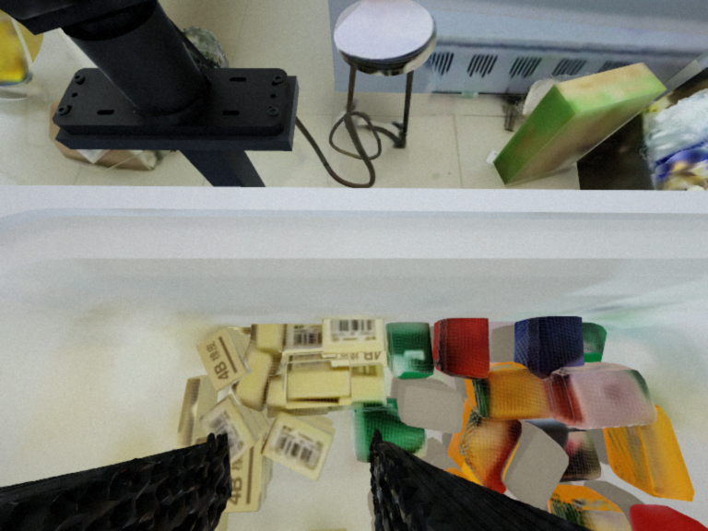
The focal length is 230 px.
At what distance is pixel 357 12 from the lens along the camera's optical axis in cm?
69.9

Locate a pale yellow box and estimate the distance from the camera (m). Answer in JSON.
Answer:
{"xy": [315, 385], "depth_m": 0.114}

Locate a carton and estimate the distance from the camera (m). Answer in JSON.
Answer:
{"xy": [563, 119], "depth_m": 0.765}

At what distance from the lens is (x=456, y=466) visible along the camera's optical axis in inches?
4.27

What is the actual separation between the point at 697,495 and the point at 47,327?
0.249m

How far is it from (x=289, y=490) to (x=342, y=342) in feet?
0.306

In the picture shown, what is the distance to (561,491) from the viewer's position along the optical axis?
4.20 inches

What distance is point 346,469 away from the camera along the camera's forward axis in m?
0.133

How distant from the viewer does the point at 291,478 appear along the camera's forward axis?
0.132 metres

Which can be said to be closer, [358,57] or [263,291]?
[263,291]

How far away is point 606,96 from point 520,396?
1138 millimetres

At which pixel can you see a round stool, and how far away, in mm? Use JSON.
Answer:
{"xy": [364, 43], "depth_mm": 657}

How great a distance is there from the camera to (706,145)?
0.718 metres

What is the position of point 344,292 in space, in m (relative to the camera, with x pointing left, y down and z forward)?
(0.003, 0.009, 0.078)

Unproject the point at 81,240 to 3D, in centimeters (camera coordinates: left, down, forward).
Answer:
(7.3, -0.7, 6.3)

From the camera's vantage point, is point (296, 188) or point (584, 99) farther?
point (584, 99)

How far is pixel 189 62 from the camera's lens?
0.614 ft

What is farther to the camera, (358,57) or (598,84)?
(598,84)

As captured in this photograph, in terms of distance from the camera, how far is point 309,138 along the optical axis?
39.29 inches

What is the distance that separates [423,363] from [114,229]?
131 millimetres
